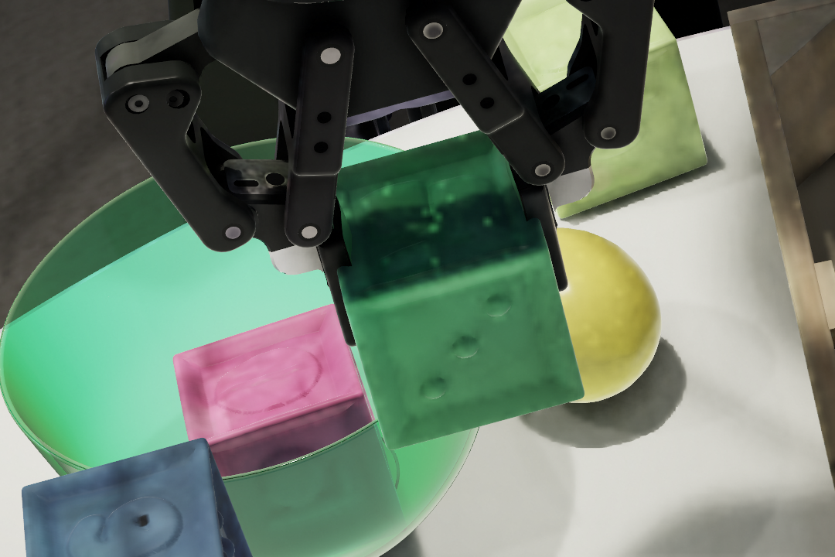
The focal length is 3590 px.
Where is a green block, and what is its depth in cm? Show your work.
Location: (465, 326)
Opposite edges: (411, 149), (487, 424)
Apparent size = √((487 − 411)² + (424 − 149)²) = 285 px
Physical size ≈ 7.5 cm
Distance = focal length × physical size / apparent size = 3590 × 7.5 / 285 = 94.5 cm
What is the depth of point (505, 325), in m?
0.918
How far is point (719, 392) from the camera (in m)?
1.117
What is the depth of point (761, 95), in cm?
113.5
